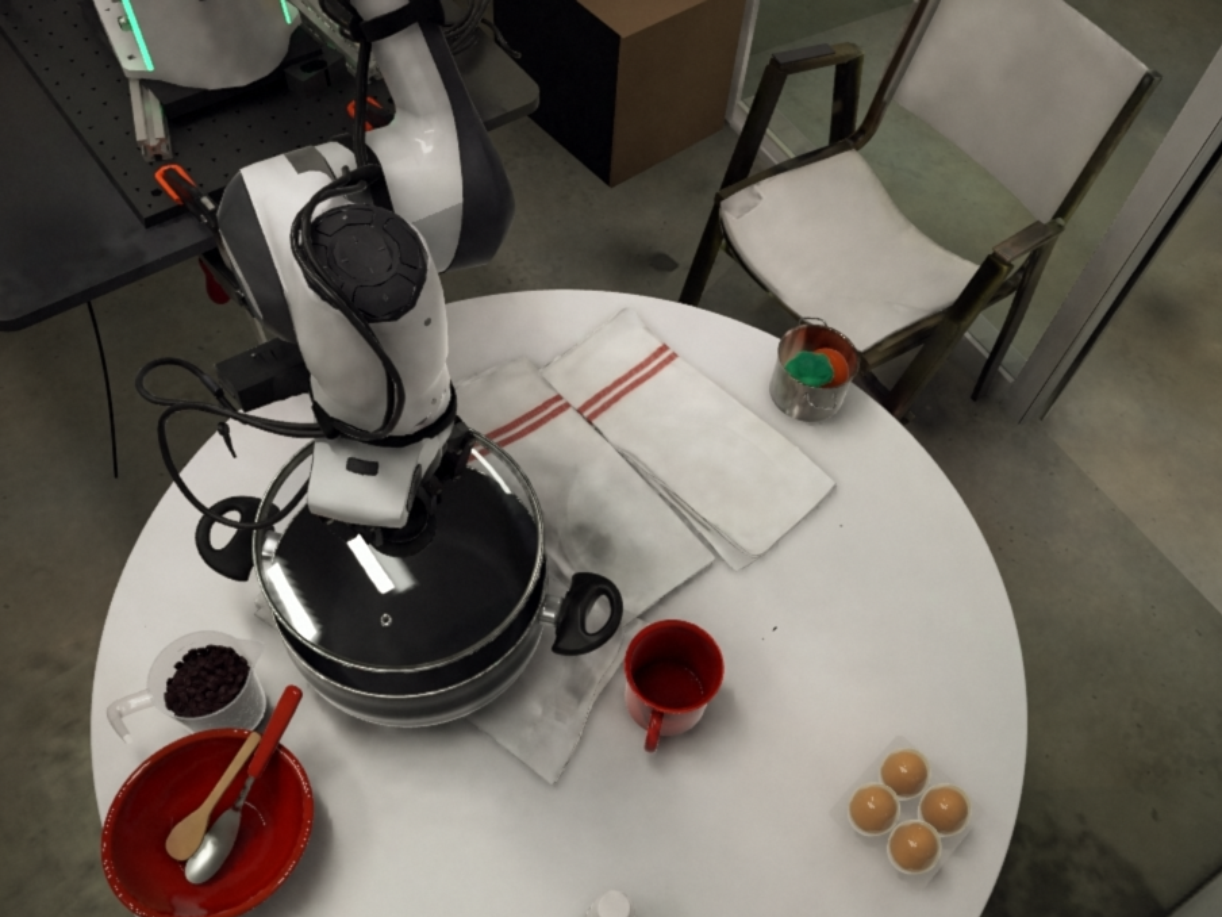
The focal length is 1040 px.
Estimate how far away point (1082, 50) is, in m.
1.645
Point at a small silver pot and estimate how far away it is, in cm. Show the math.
Position in the image: (795, 401)
Endpoints: (788, 416), (832, 328)
Span in the image = √((832 - 788)² + (416 - 328)²) = 98 px
True span ≈ 11.2 cm
Depth = focal length · true span / span in the image = 1040 · 11.2 / 98 = 118.9 cm
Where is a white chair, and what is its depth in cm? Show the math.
Position in the image: (1017, 79)
Endpoints: (757, 88), (1051, 252)
Span in the image = √((1051 - 757)² + (252 - 88)²) = 337 px
True span ≈ 57.3 cm
Depth = focal length · true span / span in the image = 1040 · 57.3 / 337 = 176.8 cm
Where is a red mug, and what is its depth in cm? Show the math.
Position in the image: (669, 655)
Endpoints: (651, 623), (692, 726)
Span in the image = √((692 - 651)² + (726 - 623)²) = 111 px
True span ≈ 10.6 cm
Depth = focal length · true span / span in the image = 1040 · 10.6 / 111 = 99.3 cm
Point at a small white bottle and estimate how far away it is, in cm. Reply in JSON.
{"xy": [608, 916], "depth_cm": 82.9}
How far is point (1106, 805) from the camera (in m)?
1.750
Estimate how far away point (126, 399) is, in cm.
191.7
